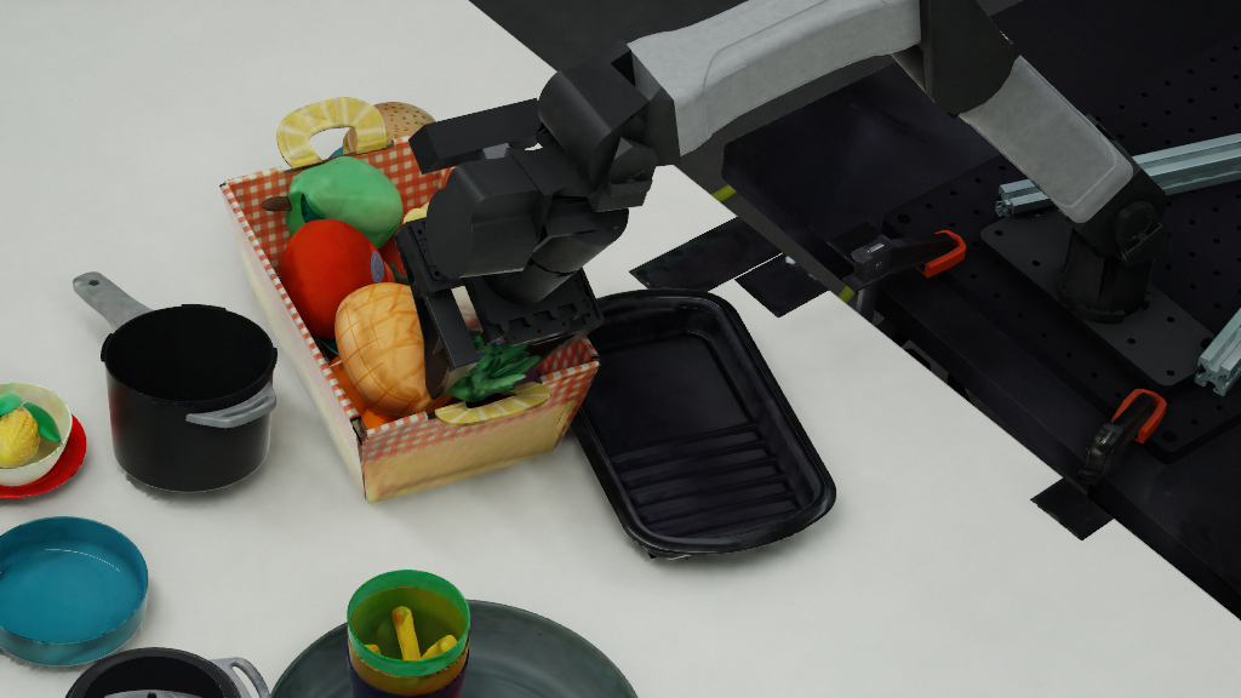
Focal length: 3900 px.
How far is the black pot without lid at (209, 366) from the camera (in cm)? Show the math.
Actual size: about 11.7 cm
Edges: (107, 391), (277, 350)
Size in pixels = sqrt((277 - 107)^2 + (391 - 350)^2) = 175 px
Distance = focal length * actual size / size in pixels = 3900 * 11.7 / 175 = 260.7 cm
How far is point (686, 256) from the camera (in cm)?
286.2
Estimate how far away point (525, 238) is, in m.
2.432
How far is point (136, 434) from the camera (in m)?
2.608
